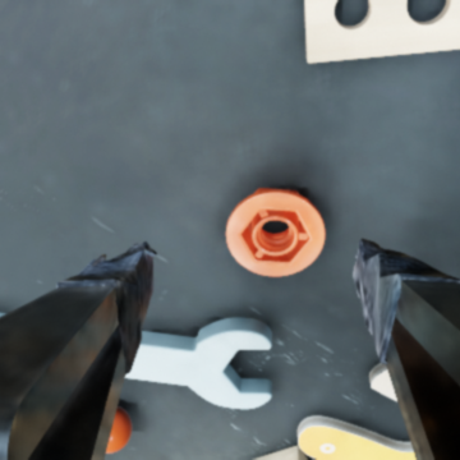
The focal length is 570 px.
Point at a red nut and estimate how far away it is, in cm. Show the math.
Pixel: (302, 217)
Edge pixels: (226, 231), (324, 231)
Size in pixels = 324 - 226 = 98 px
Actual size: about 3.4 cm
Distance from the camera = focal length * actual size / size in pixels = 570 * 3.4 / 98 = 19.8 cm
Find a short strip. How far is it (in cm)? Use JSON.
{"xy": [382, 37], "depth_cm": 17.0}
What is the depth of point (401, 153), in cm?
19.4
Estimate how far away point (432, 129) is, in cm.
18.9
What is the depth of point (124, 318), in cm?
12.4
